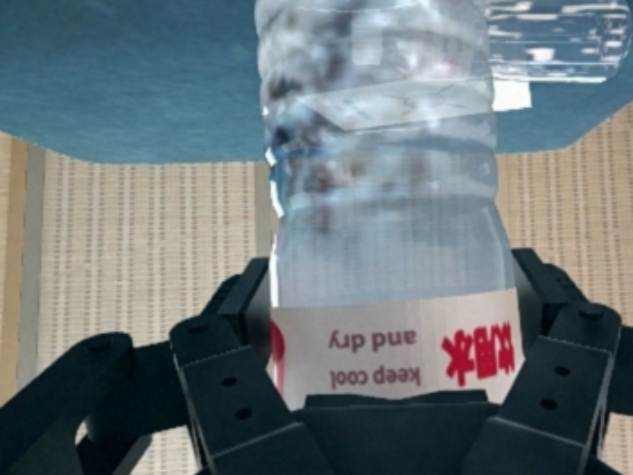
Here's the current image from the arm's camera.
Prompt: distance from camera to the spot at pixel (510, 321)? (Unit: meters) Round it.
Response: 0.12 m.

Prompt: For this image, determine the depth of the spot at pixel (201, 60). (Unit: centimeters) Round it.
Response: 43 cm.

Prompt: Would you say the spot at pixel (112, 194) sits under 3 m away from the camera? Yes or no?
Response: Yes.

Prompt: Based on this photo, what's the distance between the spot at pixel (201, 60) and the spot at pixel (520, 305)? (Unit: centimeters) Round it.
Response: 37 cm.

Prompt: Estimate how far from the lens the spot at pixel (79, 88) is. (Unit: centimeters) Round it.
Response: 50 cm.

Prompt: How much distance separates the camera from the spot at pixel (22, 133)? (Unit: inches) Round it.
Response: 25 in.

